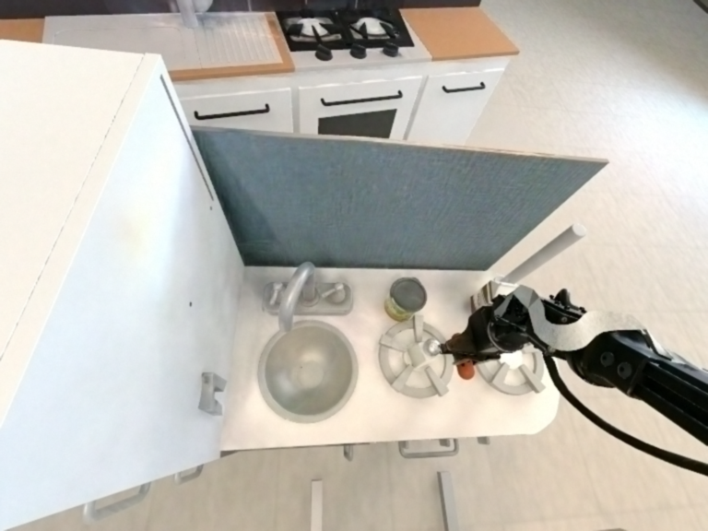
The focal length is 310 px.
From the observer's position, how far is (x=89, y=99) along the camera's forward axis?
0.221 meters

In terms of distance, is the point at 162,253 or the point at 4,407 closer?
the point at 4,407

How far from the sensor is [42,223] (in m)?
0.173

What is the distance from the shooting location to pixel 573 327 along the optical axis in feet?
0.620

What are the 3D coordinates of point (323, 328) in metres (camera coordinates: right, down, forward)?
(-0.054, 0.111, 0.545)

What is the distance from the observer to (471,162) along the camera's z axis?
373 millimetres

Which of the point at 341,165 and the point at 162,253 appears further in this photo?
the point at 341,165

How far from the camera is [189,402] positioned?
1.084 ft

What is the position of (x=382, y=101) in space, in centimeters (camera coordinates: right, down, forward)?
(9.1, -52.9, 100.3)

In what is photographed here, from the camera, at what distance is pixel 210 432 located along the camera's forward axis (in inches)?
15.89

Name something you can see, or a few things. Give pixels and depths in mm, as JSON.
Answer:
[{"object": "spout", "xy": [303, 281], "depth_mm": 407}, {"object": "tin can", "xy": [407, 301], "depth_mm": 527}, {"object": "silver-capped container", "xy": [429, 355], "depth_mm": 468}, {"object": "sink bowl", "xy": [292, 383], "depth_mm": 547}]

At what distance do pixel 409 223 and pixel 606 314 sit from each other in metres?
0.309

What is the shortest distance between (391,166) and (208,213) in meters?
0.228

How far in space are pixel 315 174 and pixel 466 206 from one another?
0.732 feet

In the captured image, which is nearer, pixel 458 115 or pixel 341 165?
pixel 341 165

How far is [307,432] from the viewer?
1.534 ft

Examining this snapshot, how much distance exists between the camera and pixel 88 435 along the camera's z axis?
181 millimetres

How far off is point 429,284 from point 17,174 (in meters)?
0.558
